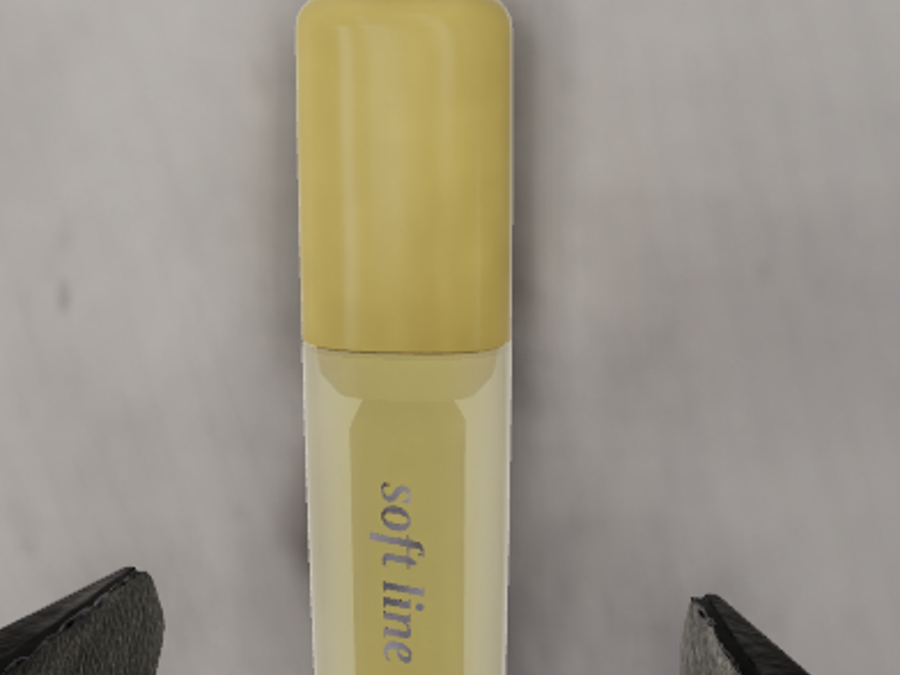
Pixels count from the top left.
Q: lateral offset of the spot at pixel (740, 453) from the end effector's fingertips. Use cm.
Right: 4.0 cm
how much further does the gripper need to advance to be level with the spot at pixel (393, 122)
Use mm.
33 mm
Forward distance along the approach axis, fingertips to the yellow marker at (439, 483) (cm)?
1.2 cm
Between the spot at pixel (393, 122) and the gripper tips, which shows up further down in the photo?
The gripper tips
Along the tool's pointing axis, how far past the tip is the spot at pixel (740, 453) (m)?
0.027 m
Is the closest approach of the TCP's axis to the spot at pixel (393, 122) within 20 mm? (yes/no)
No
